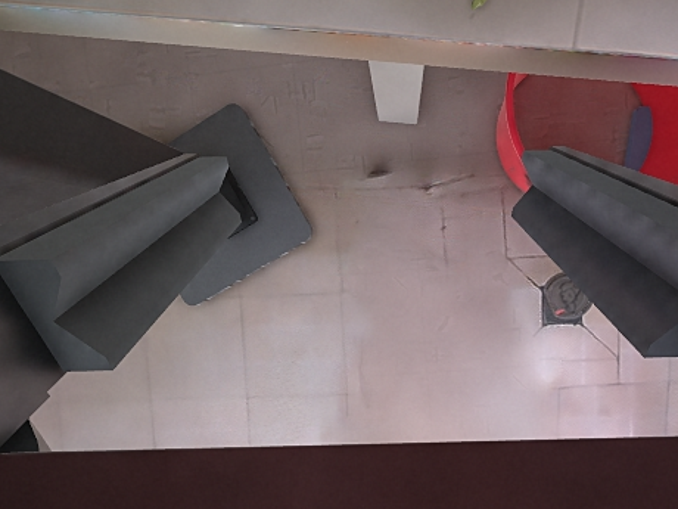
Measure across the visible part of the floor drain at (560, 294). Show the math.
True size ≈ 11.2 cm
Opposite edges: (549, 283), (579, 312)
Size in the image = √((579 − 549)² + (312 − 283)²) = 42 px
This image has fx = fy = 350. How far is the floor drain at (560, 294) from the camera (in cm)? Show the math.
Distance = focal length × true size / size in the image = 350 × 11.2 / 42 = 93.3 cm
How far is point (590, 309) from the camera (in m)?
0.949
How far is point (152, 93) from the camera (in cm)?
98.4
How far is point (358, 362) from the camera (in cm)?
100.1
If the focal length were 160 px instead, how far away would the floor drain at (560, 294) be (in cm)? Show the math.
Distance = focal length × true size / size in the image = 160 × 11.2 / 42 = 42.7 cm
